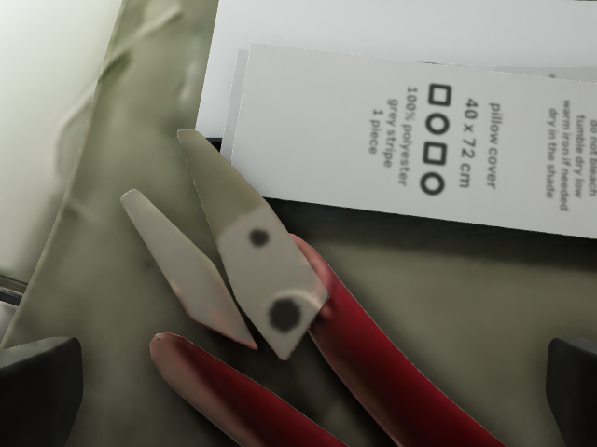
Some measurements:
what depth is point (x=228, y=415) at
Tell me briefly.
Estimated at 0.112 meters.
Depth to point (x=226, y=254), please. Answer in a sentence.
I'd say 0.120 meters.
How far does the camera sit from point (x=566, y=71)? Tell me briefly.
Somewhere near 0.134 meters.
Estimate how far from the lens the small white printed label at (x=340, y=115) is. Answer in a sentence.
The small white printed label at (x=340, y=115) sits about 0.130 meters away.
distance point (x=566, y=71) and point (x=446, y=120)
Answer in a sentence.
It's about 0.026 meters.
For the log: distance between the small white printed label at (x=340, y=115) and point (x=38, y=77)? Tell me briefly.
0.061 meters or so.
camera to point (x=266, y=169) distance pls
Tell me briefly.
0.127 meters.
